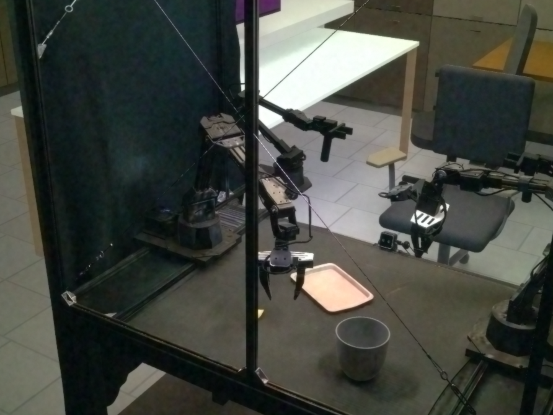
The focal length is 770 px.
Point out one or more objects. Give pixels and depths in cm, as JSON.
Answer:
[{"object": "grey pot", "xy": [361, 357], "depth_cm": 170.4}, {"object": "office chair", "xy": [478, 116], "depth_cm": 339.7}, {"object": "shallow rectangular dish", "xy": [352, 294], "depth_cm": 209.0}]

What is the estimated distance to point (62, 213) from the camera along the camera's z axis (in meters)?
1.98

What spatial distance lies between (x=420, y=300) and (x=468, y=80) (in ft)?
5.21

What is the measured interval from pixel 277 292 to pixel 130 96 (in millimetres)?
707

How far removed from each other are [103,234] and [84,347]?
0.32 m

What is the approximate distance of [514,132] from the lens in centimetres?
333.9

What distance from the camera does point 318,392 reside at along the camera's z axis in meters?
1.73

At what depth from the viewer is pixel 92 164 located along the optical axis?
201.4 cm

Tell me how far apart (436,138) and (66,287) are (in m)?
2.05

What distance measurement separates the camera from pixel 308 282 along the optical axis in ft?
7.03

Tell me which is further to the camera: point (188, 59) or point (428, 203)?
point (188, 59)

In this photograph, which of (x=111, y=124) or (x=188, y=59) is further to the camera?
(x=188, y=59)

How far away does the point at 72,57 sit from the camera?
1.87m

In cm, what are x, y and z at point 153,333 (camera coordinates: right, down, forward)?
(-31.0, 31.7, 192.4)

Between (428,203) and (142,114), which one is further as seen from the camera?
(142,114)

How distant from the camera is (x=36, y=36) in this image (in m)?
1.73

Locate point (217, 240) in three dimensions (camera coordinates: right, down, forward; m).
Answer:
(-0.173, 0.097, 2.253)

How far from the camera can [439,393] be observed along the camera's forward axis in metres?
1.72
